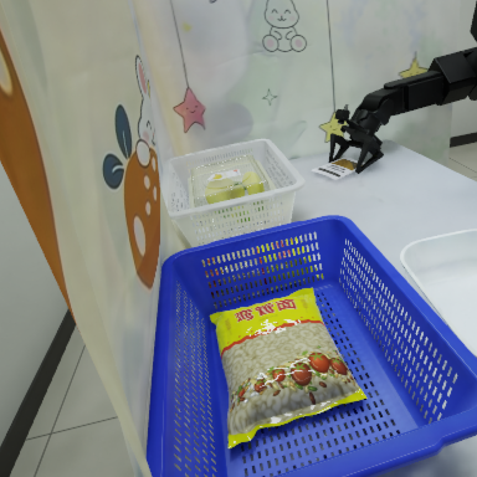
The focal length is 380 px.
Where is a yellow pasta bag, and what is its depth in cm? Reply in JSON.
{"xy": [256, 342], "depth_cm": 44.7}
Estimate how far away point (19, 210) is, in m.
1.559
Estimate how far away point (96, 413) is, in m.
1.340
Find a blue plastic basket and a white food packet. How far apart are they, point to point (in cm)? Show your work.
Blue plastic basket: at (413, 445), depth ≈ 25.6 cm
White food packet: at (350, 167), depth ≈ 95.9 cm
Difference across the image ≈ 33.3 cm
Depth difference = 95.9 - 25.6 = 70.3 cm
Distance = √(difference across the image² + depth difference²) = √(33.3² + 70.3²) = 77.8 cm
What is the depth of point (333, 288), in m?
0.566
